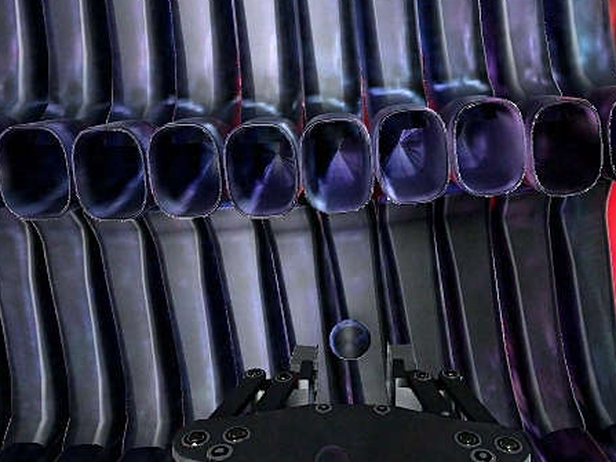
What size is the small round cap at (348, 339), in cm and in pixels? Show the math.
Actual span ≈ 1.7 cm
Edges: (329, 339), (370, 339)
Span in the image = 370 - 329 = 41 px
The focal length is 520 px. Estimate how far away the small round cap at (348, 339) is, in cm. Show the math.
Distance from the camera = focal length * actual span / span in the image = 520 * 1.7 / 41 = 21.6 cm
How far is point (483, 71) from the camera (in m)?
0.201
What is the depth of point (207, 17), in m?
0.199
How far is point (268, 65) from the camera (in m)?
0.202
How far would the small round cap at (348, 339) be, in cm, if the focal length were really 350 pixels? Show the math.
Distance from the camera = focal length * actual span / span in the image = 350 * 1.7 / 41 = 14.5 cm
